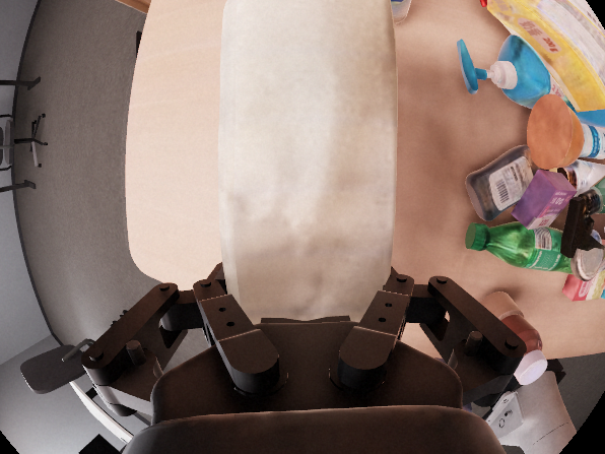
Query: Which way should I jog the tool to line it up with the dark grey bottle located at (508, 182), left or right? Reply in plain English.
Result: Measured against the claw, the dark grey bottle located at (508, 182) lies right.
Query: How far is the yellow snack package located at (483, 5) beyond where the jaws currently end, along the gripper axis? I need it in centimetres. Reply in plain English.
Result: The fingertips would draw even with the yellow snack package located at (483, 5) after a forward move of 6.4 centimetres.
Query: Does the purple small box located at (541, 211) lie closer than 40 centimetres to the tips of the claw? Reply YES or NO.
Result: YES
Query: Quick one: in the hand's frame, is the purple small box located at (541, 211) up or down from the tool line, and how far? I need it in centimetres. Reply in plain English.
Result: The up/down move of the end effector in its own frame that lines it up with the purple small box located at (541, 211) is 2.6 centimetres up.
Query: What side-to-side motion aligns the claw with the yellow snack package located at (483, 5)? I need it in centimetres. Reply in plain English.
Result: Relative to the jaws, the side-to-side position of the yellow snack package located at (483, 5) is 21.2 centimetres to the right.
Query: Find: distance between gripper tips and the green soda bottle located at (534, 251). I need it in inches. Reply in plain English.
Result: From the fingertips, the distance to the green soda bottle located at (534, 251) comes to 11.2 inches.
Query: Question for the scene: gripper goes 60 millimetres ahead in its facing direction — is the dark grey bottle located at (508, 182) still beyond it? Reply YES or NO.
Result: YES
